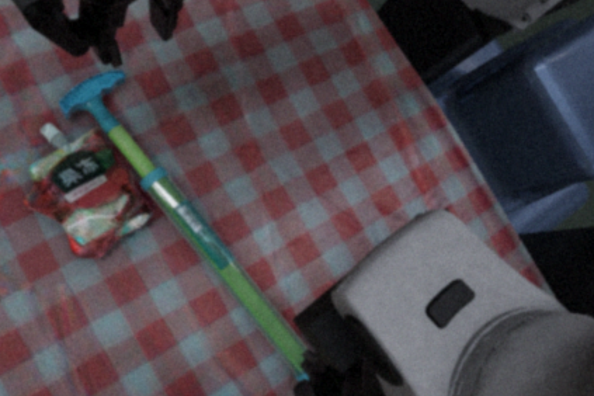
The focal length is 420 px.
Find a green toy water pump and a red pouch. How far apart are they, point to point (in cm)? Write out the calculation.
Green toy water pump: pixel (229, 278), depth ~ 42.7 cm
Red pouch: pixel (73, 174), depth ~ 40.7 cm
Gap across the image ~ 18.1 cm
Depth gap = 42.7 - 40.7 = 2.0 cm
Straight-line distance = sqrt(gap across the image**2 + depth gap**2) = sqrt(18.1**2 + 2.0**2) = 18.2 cm
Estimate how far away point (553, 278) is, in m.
0.658
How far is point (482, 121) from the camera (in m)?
0.697
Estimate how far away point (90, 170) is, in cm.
41.1
